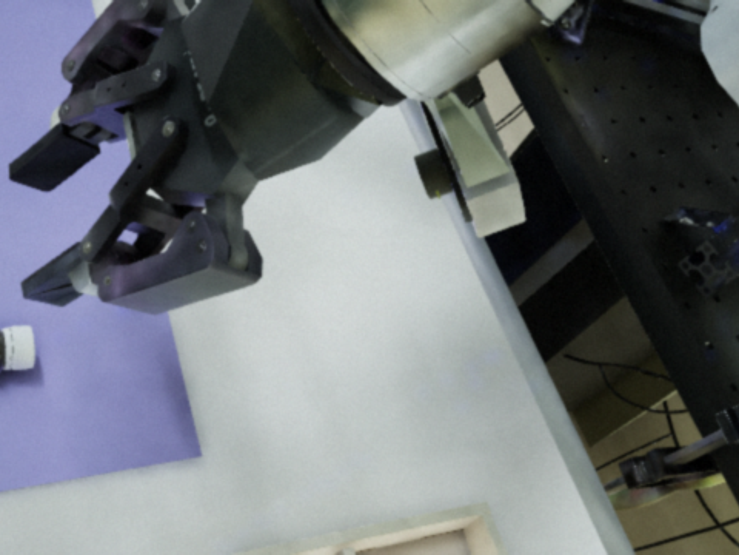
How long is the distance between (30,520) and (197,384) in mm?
112

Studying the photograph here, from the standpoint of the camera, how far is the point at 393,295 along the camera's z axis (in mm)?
592

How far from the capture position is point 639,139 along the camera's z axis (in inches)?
27.16

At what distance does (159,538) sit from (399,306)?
0.213 metres

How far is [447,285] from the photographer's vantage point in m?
0.614

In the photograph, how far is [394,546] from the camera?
49.8 cm

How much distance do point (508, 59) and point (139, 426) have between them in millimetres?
411

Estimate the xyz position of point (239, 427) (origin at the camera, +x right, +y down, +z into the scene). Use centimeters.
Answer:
(-7.1, 8.1, 50.1)

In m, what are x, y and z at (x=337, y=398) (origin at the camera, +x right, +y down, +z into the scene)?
(-0.018, 0.070, 0.536)

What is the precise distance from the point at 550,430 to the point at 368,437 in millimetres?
126

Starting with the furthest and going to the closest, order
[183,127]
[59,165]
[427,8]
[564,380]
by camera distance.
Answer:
[564,380] → [59,165] → [183,127] → [427,8]

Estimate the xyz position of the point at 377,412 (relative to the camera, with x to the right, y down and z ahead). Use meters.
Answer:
(0.005, 0.079, 0.542)

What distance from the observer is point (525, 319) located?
1.205 meters

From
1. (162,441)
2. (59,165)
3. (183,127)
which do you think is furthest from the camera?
(162,441)

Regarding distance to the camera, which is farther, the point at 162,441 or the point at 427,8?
the point at 162,441

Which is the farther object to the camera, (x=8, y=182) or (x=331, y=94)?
(x=8, y=182)

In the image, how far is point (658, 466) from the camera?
2.008 feet

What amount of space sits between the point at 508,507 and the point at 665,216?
24.5cm

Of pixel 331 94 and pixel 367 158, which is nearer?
pixel 331 94

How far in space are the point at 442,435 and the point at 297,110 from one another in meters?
0.291

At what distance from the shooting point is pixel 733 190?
706 mm

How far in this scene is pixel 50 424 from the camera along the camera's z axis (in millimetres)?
459

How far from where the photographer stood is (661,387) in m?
1.382
